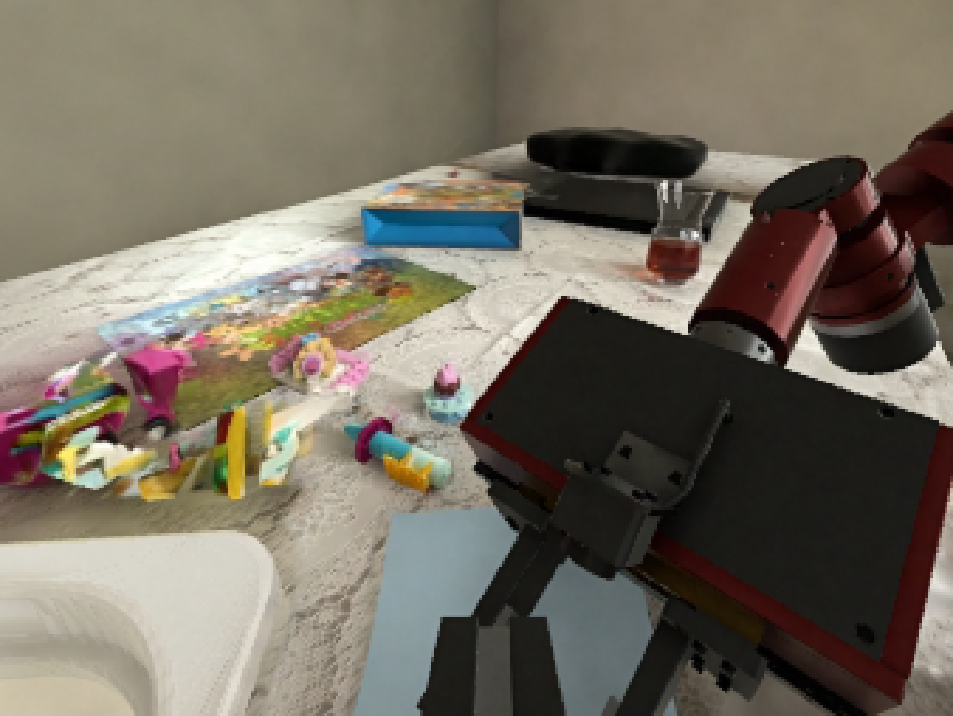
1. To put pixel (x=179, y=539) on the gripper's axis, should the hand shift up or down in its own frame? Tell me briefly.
Move the gripper down.
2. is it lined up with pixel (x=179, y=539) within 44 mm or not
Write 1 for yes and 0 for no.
0
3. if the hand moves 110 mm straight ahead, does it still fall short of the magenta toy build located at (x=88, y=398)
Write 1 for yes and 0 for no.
1
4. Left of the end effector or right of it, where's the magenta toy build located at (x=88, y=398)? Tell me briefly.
Hmm, left.
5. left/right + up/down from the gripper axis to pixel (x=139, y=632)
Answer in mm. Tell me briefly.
The gripper should go 94 mm left and 21 mm down.
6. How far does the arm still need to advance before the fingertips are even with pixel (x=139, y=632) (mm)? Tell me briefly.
I'd say 43 mm.
